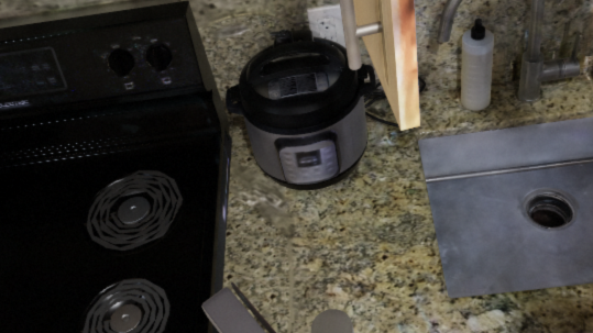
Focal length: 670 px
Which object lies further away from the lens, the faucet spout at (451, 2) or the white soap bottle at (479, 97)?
The white soap bottle is further.
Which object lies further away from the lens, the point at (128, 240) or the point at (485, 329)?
The point at (128, 240) is further.
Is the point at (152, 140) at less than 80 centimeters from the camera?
No
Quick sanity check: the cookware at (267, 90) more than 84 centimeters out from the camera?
Yes
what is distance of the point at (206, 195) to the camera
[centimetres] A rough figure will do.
The depth is 131 centimeters.
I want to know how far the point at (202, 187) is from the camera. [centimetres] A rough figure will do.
About 133 centimeters from the camera.
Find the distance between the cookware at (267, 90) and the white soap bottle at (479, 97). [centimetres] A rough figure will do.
Just about 47 centimeters.
